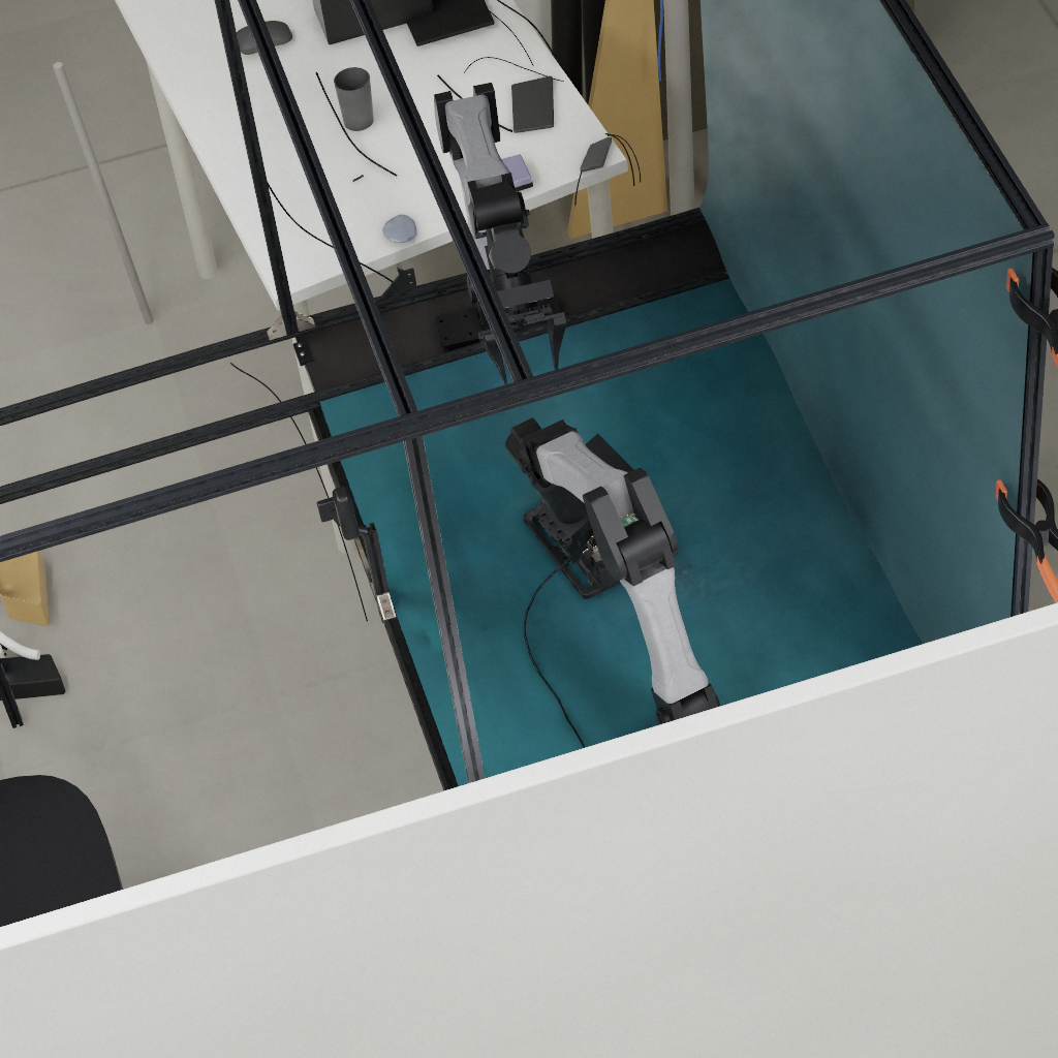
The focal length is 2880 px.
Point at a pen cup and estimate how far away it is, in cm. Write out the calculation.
Pixel: (352, 100)
Endpoints: (350, 67), (359, 131)
Apparent size = √((359 - 350)² + (131 - 67)²) = 65 px
Real size ≈ 11.1 cm
Distance from the camera = focal length · real size / apparent size = 2880 · 11.1 / 65 = 491.8 cm
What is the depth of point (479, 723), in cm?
412.4
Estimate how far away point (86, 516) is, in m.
3.08
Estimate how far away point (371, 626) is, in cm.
520.1
